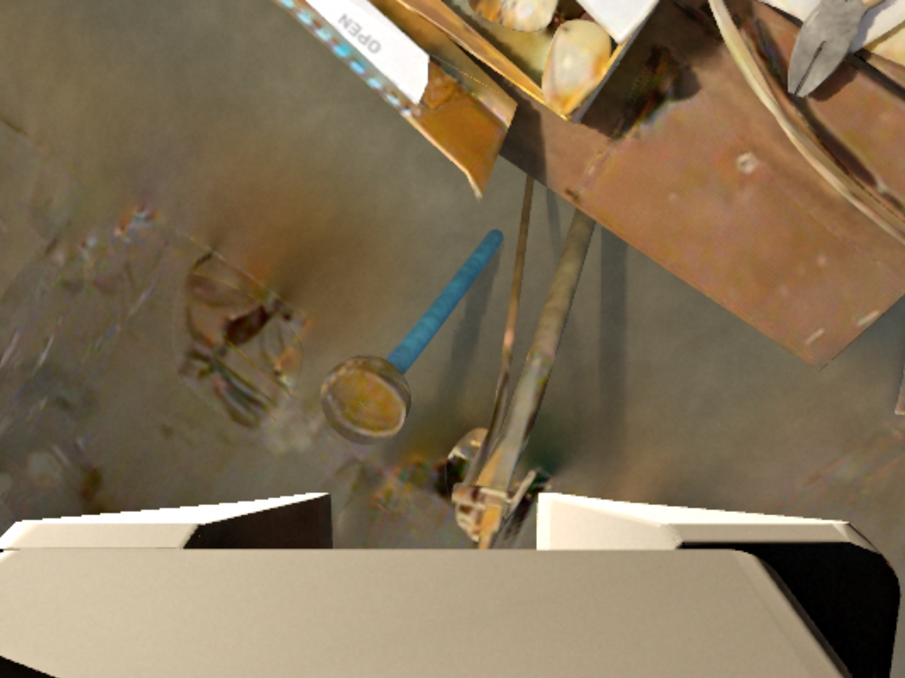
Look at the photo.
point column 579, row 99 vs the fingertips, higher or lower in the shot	Higher.
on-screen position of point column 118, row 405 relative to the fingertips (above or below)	Above.
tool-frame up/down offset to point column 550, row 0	Up: 121 mm.
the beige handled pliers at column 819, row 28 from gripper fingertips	414 mm.
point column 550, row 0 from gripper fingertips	358 mm.
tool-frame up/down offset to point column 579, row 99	Up: 74 mm.
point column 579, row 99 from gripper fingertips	353 mm.
